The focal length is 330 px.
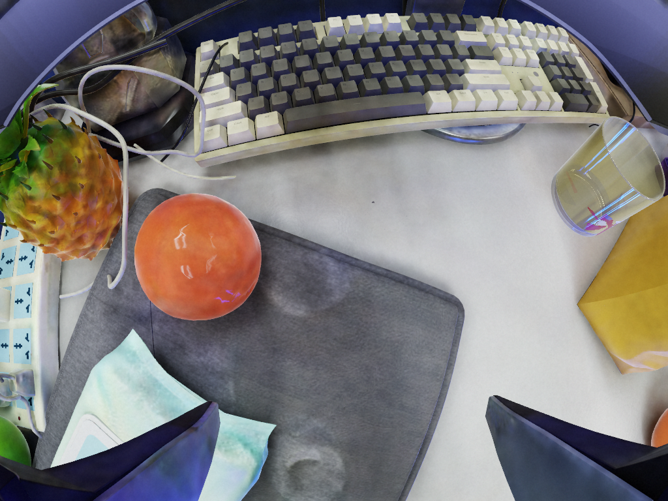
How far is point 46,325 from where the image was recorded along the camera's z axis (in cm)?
20.8

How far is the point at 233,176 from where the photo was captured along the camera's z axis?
0.873 ft

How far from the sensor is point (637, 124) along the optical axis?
290mm

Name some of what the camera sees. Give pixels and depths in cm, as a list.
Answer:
- clear cup (607, 197): 19.3 cm
- reddish-orange fruit (197, 255): 15.1 cm
- grey white keyboard (297, 75): 25.6 cm

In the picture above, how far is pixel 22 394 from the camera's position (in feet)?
0.54

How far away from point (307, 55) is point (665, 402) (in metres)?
0.50

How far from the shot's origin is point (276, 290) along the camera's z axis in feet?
0.71

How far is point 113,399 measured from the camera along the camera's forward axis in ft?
0.49

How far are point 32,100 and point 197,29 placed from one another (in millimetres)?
206

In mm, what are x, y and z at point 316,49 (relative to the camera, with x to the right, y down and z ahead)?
(-16, -177, 253)

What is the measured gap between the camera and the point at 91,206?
0.621 feet

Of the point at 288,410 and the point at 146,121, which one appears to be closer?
the point at 288,410

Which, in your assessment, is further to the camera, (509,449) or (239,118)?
(239,118)

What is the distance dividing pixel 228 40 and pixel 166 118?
0.323 ft

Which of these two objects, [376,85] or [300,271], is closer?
[300,271]

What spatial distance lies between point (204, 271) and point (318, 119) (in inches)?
5.96

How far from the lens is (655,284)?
143mm

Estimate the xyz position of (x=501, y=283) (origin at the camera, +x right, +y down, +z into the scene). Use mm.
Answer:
(133, 26, 238)
